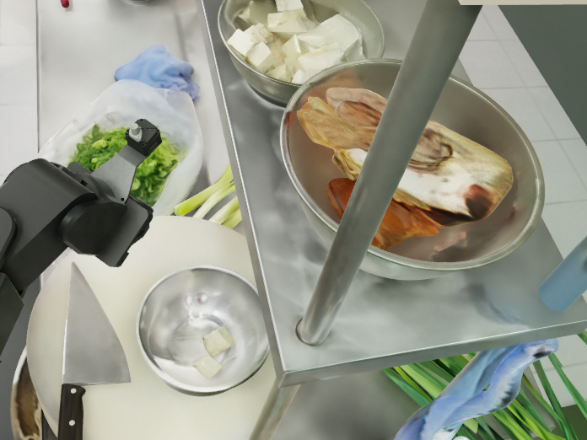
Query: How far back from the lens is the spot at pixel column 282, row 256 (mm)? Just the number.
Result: 620
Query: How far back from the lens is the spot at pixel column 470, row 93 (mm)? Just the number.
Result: 652
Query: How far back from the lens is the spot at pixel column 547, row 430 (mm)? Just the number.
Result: 1054
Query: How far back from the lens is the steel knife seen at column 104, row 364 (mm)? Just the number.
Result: 901
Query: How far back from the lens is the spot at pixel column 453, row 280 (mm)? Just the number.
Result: 640
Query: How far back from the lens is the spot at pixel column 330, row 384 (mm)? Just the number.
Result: 1063
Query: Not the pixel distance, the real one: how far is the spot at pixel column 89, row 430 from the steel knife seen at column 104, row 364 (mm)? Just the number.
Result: 82
